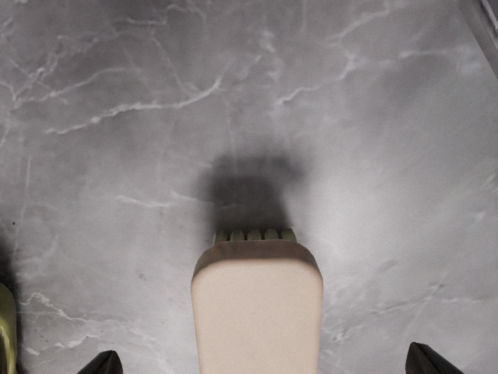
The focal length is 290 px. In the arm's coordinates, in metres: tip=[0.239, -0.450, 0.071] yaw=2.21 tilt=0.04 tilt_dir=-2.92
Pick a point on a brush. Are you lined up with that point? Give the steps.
Brush: at (266, 294)
Where the gripper would land: (259, 296)
Error right in the picture ≈ 0.003 m
Error up in the picture ≈ 0.000 m
Picture right, in the arm's axes = (cos(yaw), sin(yaw)) = (cos(2.21), sin(2.21)) = (-0.597, 0.803)
Picture up, in the arm's axes = (-sin(yaw), cos(yaw)) = (-0.803, -0.597)
Move = error right * picture right + error up * picture up = 0.003 * (-0.597, 0.803) + 0.000 * (-0.803, -0.597) = (-0.002, 0.002) m
Goal = tip + move = (0.239, -0.450) + (-0.002, 0.002) = (0.237, -0.448) m
Distance to move = sqrt((-0.002)^2 + 0.002^2) = 0.003 m
Lined up (within 0.02 m)? 0.003 < 0.02, so yes
